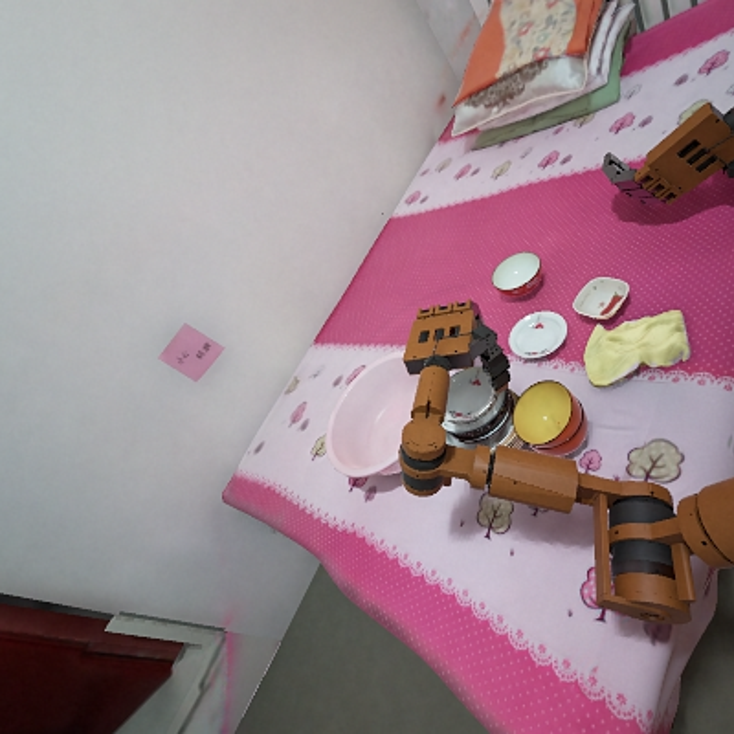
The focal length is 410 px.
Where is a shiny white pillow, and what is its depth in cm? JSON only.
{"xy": [560, 68], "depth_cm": 130.4}
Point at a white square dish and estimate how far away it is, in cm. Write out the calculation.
Location: (591, 298)
Edge pixels: (590, 317), (611, 277)
Size in pixels = sqrt((611 - 590)**2 + (317 - 277)**2) = 45 px
True size ~ 9.8 cm
Distance from the camera = focal length * true size / size in pixels = 410 * 9.8 / 45 = 89.3 cm
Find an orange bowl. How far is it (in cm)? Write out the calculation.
Location: (540, 419)
Edge pixels: (521, 440), (570, 391)
Size in pixels = sqrt((570 - 521)**2 + (440 - 391)**2) = 69 px
True size ~ 13.1 cm
Distance from the camera = focal length * true size / size in pixels = 410 * 13.1 / 69 = 77.8 cm
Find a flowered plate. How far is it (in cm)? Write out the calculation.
Location: (525, 336)
Edge pixels: (510, 334), (566, 334)
Size in pixels = 566 - 510 = 56 px
True size ~ 13.3 cm
Distance from the camera = focal length * true size / size in pixels = 410 * 13.3 / 56 = 97.4 cm
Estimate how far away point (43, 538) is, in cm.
111.9
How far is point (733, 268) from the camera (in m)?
0.819
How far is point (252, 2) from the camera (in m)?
1.374
